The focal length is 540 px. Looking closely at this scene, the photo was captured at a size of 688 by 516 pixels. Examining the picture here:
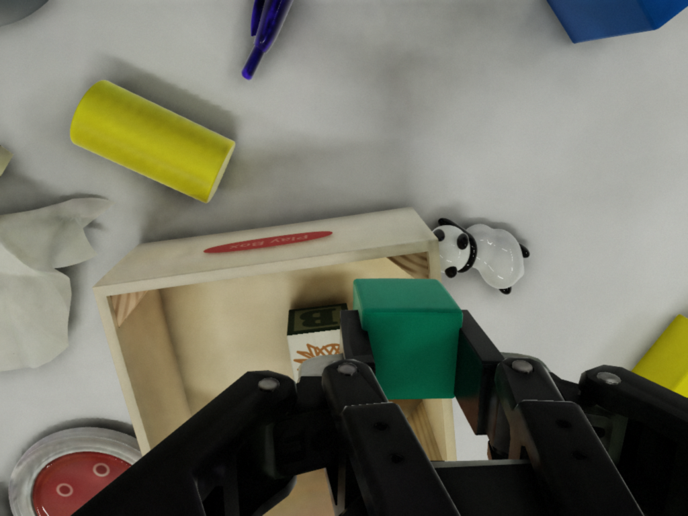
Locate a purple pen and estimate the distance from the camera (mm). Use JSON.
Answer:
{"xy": [269, 21], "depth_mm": 221}

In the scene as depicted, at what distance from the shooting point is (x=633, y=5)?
187 millimetres

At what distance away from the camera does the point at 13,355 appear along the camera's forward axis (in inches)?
10.40

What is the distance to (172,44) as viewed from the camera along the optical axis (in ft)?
0.768

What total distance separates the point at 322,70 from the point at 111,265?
138 mm

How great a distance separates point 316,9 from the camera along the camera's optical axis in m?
0.233

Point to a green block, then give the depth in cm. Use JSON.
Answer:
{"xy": [412, 358], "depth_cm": 15.7}

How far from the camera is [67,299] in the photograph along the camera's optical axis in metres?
0.251

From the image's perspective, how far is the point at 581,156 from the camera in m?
0.260

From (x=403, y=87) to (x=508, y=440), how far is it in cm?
16.9

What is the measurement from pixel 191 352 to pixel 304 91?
0.143m

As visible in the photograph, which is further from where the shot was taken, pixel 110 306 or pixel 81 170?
pixel 81 170

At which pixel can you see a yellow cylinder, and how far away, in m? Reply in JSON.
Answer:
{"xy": [181, 156], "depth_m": 0.221}

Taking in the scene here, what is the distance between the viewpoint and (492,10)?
237 mm

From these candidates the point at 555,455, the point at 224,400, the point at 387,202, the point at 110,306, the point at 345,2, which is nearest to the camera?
the point at 555,455

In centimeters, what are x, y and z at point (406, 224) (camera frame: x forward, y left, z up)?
(23.1, -2.7, 1.5)

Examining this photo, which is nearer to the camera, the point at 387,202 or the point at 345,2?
the point at 345,2

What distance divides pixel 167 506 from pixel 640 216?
0.265m

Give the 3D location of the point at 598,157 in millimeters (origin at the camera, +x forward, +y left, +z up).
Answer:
(260, -123, 49)

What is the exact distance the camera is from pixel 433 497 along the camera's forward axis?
0.078 m
